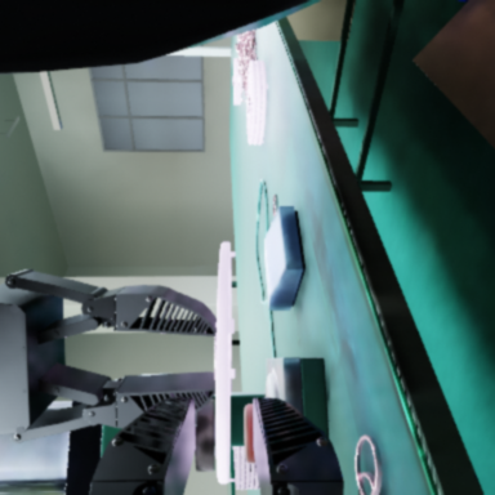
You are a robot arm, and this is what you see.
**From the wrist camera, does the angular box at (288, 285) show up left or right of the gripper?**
right

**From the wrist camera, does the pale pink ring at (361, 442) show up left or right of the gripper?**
right

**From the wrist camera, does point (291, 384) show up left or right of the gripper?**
right

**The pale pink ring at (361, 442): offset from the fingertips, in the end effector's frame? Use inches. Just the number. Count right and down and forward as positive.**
3.0, 1.6, 2.0

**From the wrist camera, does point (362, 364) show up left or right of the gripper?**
right

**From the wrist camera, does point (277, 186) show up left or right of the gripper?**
right

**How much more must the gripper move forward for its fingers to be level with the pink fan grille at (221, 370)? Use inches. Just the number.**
0.5

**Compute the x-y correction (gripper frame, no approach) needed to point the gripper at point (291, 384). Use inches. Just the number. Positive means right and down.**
1.9, 1.8

